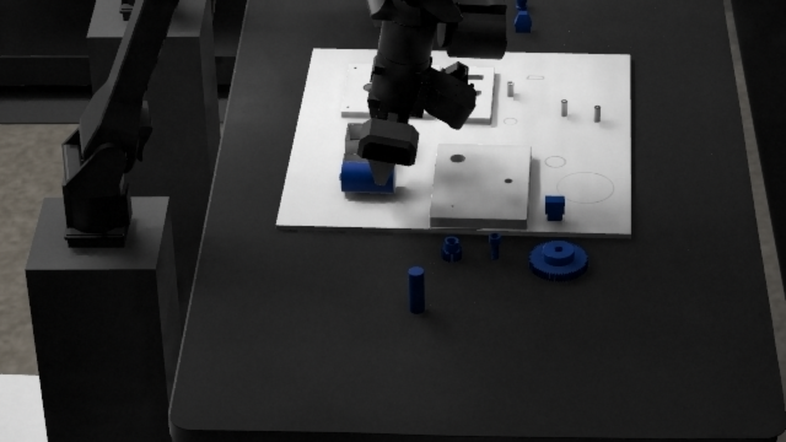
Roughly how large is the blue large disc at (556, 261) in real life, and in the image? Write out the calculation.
Physical size ≈ 6.3 cm
Edges: (528, 261), (588, 261)
Apparent size = 588 - 528 = 60 px
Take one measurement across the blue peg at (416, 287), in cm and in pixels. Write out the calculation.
Physical size ≈ 5.2 cm
Edges: (416, 266), (416, 314)
Apparent size = 314 - 266 = 48 px
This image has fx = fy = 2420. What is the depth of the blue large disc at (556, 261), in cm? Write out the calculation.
Depth = focal length × physical size / apparent size = 2420 × 6.3 / 60 = 254.1 cm
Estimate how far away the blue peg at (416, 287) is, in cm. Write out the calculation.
Depth = focal length × physical size / apparent size = 2420 × 5.2 / 48 = 262.2 cm
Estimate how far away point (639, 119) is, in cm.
280.4
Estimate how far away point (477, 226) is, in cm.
261.1
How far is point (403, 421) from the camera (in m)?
2.351
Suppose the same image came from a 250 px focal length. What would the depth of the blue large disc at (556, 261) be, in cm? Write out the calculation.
Depth = focal length × physical size / apparent size = 250 × 6.3 / 60 = 26.2 cm
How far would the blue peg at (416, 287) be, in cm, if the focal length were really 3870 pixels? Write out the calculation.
Depth = focal length × physical size / apparent size = 3870 × 5.2 / 48 = 419.2 cm
